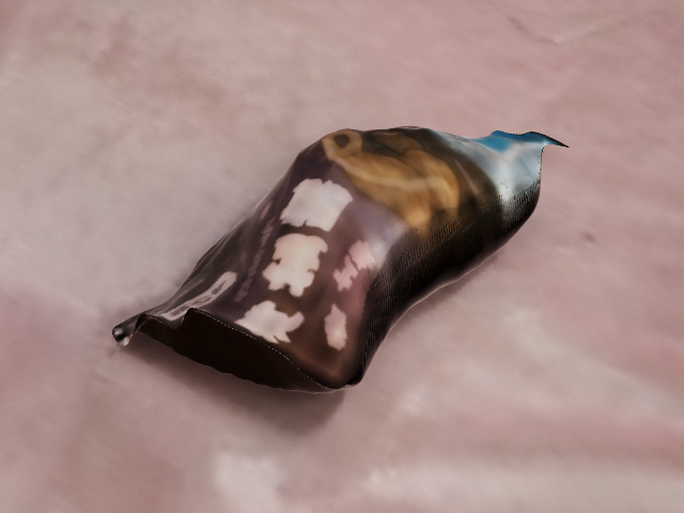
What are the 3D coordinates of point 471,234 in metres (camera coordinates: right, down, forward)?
(0.051, -0.009, 0.472)

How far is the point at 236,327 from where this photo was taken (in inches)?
16.71

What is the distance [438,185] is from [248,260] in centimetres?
7.9

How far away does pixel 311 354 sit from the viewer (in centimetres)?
42.3

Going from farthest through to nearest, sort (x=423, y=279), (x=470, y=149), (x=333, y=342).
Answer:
(x=470, y=149), (x=423, y=279), (x=333, y=342)

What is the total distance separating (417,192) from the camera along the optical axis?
45.6 centimetres

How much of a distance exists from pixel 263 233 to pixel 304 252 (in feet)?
0.071

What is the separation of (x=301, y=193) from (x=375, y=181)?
1.11 inches

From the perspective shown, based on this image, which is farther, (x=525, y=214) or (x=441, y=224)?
(x=525, y=214)

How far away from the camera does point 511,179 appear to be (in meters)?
0.490

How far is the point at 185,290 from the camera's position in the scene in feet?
1.493

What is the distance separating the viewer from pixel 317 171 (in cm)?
45.2

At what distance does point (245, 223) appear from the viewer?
0.465m

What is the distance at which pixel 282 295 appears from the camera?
0.431 meters

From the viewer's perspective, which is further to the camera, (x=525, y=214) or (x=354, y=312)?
(x=525, y=214)

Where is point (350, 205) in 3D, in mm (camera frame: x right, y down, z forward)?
(3, -19, 442)

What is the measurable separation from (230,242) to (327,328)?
0.063m
